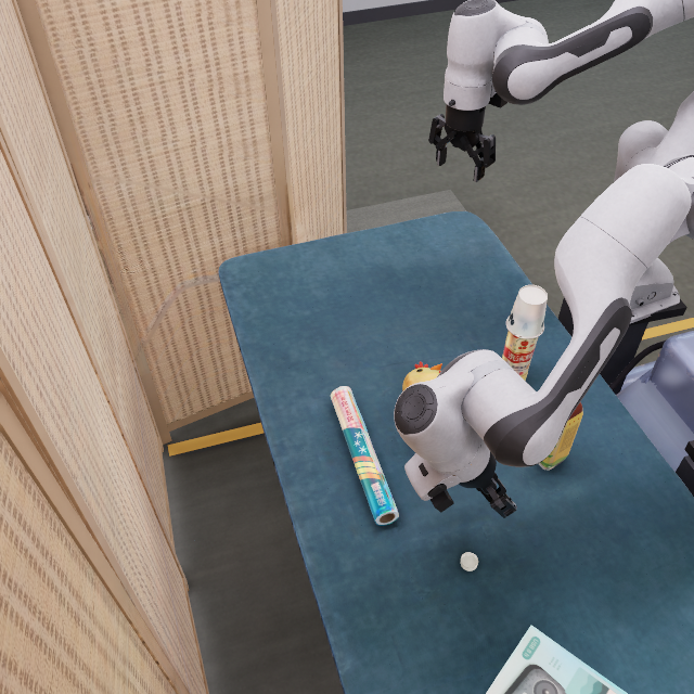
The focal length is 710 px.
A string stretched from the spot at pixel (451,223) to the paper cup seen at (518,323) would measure 0.59 metres.
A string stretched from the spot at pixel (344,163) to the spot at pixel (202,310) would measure 0.72 metres.
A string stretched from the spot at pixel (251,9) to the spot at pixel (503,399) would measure 1.08 metres.
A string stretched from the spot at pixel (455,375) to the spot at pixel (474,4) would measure 0.69 metres.
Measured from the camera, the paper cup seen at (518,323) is 1.34 metres away.
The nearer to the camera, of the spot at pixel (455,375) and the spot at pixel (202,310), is the spot at pixel (455,375).
